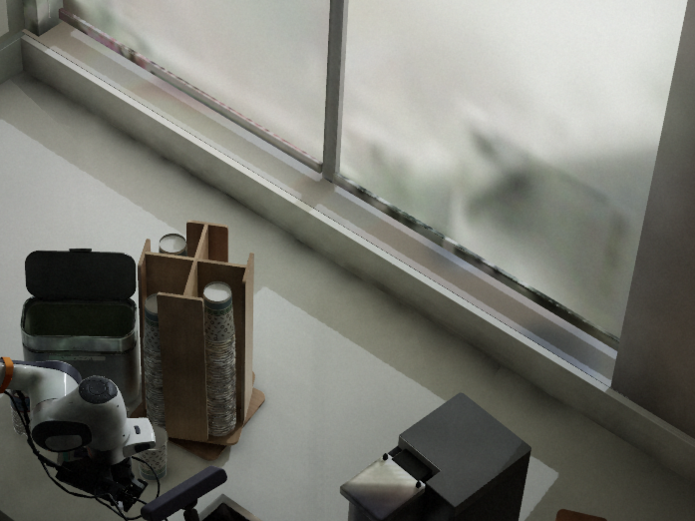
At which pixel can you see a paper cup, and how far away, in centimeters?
(218,308), 418.4 centimeters

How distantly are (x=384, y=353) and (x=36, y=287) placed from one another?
80.4cm

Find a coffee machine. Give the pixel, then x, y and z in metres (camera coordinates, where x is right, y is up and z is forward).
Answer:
(460, 489), at (0.218, -0.443, 3.996)

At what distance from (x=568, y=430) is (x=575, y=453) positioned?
0.07m

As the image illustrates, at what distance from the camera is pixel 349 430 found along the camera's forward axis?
4.52m

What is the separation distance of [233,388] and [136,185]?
857 millimetres

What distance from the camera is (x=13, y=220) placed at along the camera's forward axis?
16.222 ft

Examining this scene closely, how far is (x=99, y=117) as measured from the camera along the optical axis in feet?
17.13

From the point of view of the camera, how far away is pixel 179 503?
382.0cm

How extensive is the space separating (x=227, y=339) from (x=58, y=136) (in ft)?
3.72

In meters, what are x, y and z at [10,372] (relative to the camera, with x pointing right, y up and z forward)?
(-0.633, -0.211, 3.885)

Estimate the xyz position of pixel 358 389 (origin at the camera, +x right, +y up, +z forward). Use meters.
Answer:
(0.024, -0.288, 4.608)

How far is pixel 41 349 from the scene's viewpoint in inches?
173.74

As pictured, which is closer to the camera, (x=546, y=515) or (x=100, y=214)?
(x=546, y=515)

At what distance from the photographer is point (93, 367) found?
14.619ft

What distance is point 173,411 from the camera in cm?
439.0

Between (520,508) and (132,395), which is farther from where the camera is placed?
(132,395)

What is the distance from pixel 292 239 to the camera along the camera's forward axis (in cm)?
493.9
